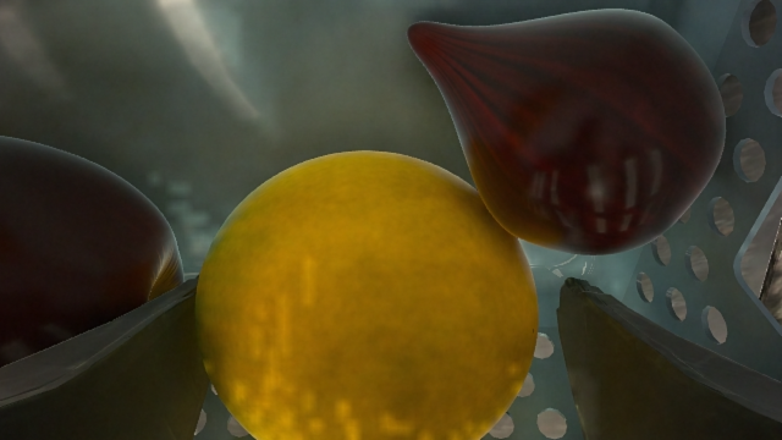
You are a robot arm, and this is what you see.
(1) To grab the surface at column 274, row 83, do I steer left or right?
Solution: left
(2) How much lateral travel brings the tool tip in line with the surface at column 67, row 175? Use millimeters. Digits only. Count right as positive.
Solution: -71
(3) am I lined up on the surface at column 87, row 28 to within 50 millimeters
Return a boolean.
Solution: false
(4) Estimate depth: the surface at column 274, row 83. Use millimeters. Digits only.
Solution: 132
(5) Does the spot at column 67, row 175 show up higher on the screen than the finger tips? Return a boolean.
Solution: true
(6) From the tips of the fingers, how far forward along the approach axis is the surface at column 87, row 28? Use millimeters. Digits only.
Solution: 33
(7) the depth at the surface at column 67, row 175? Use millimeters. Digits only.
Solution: 122
